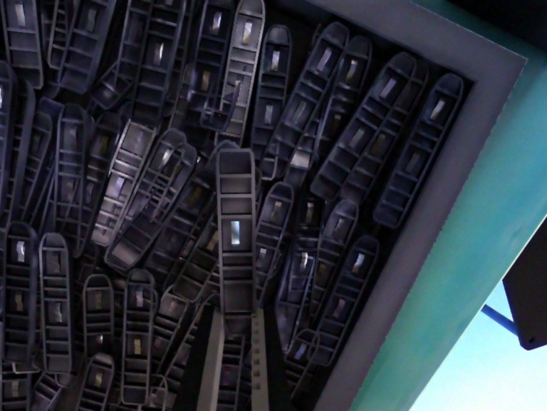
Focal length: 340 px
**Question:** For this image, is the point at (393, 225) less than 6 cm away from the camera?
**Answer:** No.

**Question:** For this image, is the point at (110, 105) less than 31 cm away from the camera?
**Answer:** Yes.

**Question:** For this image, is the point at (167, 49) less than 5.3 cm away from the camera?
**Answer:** No.

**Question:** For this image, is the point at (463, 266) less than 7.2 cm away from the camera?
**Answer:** No.

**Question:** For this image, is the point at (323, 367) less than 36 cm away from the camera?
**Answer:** Yes.

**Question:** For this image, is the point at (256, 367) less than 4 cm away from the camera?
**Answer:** No.

